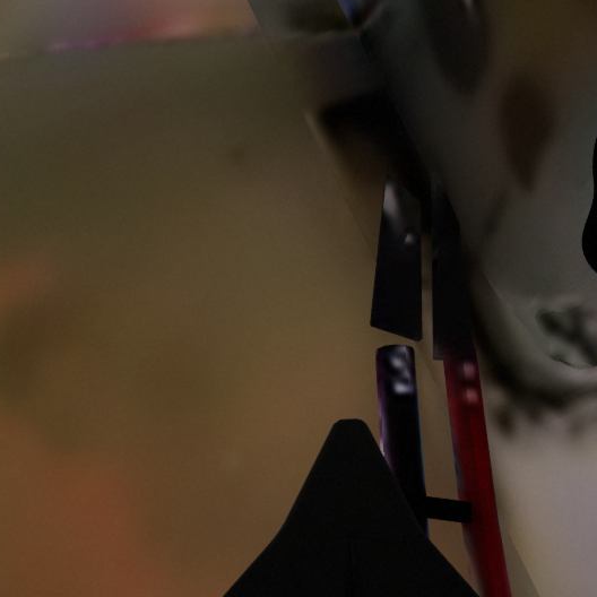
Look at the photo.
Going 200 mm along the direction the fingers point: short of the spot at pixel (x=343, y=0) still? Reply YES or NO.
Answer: NO.
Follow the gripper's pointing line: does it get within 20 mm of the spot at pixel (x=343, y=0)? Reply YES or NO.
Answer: NO.
